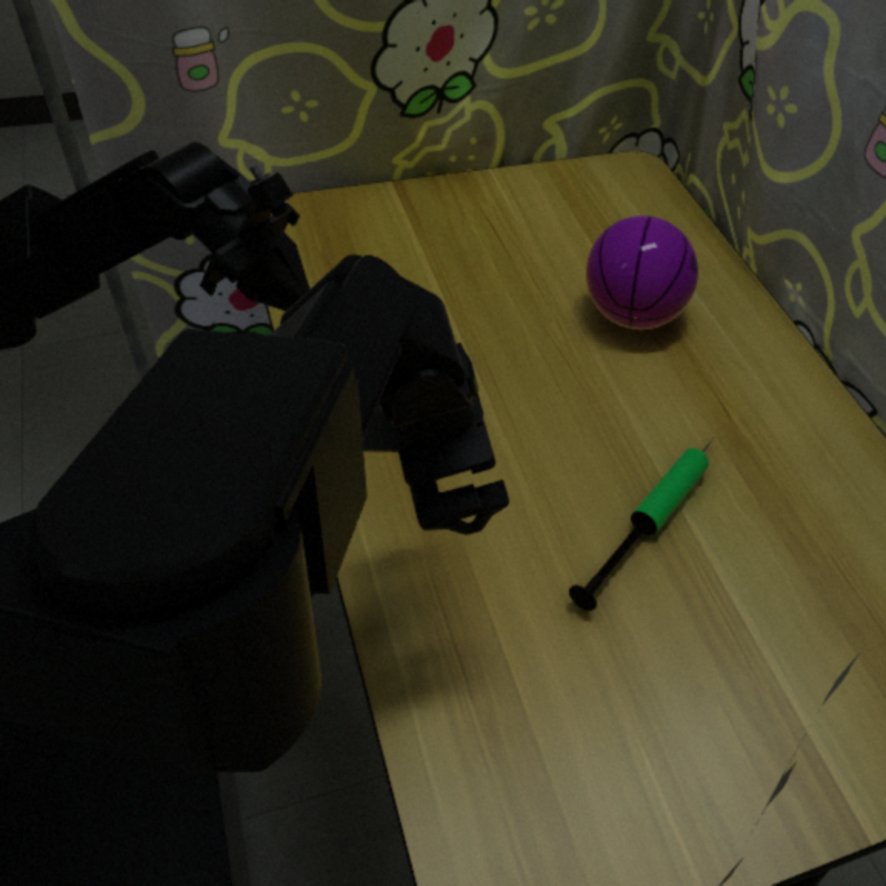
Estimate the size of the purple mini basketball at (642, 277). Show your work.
True size ≈ 12.8 cm
Endpoints: (642, 215), (642, 328)
Size in the image = 328 − 215 = 113 px
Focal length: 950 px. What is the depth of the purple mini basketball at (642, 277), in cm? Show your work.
Depth = focal length × true size ÷ size in the image = 950 × 12.8 ÷ 113 = 107.6 cm
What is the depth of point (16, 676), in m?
0.339
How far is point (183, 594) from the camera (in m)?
0.319
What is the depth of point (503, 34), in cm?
122.8
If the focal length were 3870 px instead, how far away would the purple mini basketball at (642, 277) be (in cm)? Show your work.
Depth = focal length × true size ÷ size in the image = 3870 × 12.8 ÷ 113 = 438.4 cm
